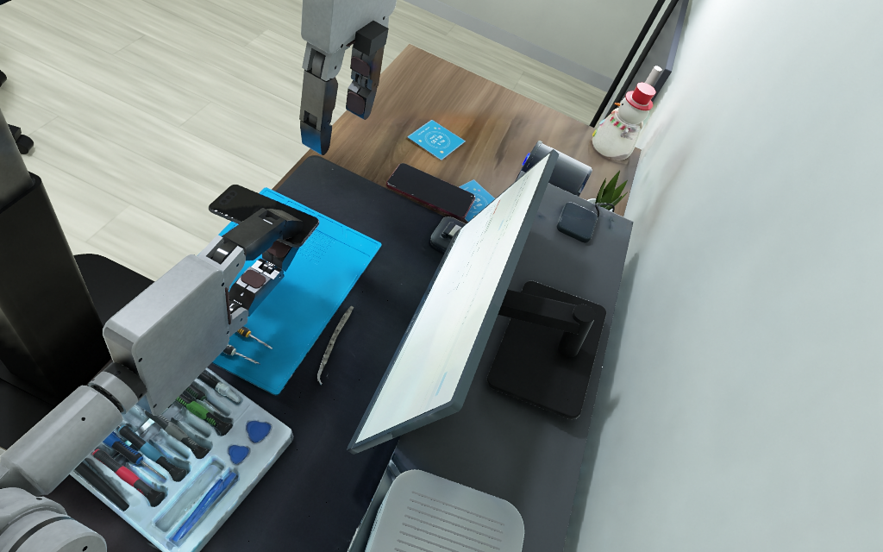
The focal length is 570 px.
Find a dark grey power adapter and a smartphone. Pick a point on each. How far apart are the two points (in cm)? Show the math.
Dark grey power adapter: pixel (570, 220), depth ≈ 87.3 cm
Smartphone: pixel (416, 181), depth ≈ 109.0 cm
Gap across the image ≈ 26.1 cm
Depth gap = 109.0 − 87.3 = 21.7 cm
Distance = √(gap across the image² + depth gap²) = √(26.1² + 21.7²) = 33.9 cm
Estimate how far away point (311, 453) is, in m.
0.747
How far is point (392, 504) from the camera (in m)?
0.496
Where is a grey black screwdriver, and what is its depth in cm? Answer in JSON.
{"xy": [198, 454], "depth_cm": 69.5}
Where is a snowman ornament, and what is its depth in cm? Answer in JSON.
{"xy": [635, 104], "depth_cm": 121.1}
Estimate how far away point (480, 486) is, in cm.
60.6
